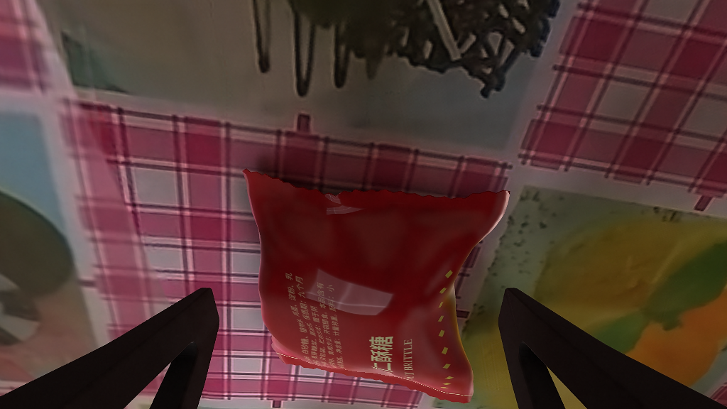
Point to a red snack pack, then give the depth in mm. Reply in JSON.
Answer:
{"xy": [385, 247], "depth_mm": 99}

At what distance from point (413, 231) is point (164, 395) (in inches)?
2.88

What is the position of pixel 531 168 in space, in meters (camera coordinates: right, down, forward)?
(0.051, -0.011, 0.116)

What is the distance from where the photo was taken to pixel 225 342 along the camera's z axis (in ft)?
0.487

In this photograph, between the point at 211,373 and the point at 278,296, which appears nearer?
the point at 278,296

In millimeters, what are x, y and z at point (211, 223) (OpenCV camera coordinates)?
(-48, 6, 120)

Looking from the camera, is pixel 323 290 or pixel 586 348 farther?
pixel 323 290

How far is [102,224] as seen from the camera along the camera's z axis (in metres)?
0.116

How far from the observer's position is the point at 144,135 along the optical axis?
104 millimetres

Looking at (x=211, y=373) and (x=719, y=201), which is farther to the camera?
(x=211, y=373)

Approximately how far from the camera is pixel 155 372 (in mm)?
80

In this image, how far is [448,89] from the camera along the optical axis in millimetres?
104

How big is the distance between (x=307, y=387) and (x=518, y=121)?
137 millimetres

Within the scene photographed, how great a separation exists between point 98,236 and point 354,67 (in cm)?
9.4

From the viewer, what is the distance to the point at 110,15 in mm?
90

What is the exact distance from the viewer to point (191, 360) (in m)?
0.098

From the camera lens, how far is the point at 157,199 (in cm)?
11.4

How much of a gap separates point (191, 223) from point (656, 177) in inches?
5.70
